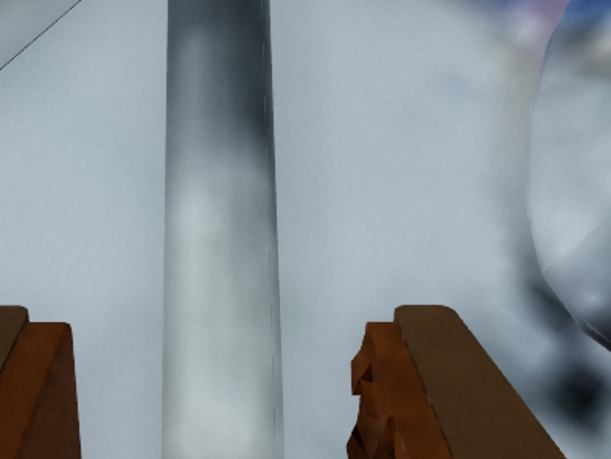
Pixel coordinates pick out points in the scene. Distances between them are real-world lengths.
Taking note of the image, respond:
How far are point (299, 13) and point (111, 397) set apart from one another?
4.1 centimetres

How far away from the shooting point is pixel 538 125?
0.258 feet

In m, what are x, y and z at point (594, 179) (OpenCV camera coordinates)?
(0.024, -0.004, 0.074)

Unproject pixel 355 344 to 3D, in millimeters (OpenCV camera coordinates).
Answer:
(4, 10, 73)

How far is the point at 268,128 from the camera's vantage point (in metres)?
0.071

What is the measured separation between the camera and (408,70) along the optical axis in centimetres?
8.4

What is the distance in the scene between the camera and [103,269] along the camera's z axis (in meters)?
0.074

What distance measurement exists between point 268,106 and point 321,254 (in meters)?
0.014

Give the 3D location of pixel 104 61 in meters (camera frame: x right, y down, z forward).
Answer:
(-0.019, -0.016, 0.082)

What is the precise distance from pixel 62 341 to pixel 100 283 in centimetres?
1.7

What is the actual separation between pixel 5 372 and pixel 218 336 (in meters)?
0.015

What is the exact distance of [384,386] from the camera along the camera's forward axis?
55 millimetres

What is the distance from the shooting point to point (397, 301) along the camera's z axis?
75mm

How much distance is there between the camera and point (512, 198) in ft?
0.262

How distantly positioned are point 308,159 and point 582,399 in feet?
0.101

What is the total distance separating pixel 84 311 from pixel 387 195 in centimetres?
2.8

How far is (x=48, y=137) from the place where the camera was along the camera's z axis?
0.258ft

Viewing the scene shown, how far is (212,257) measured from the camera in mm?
64
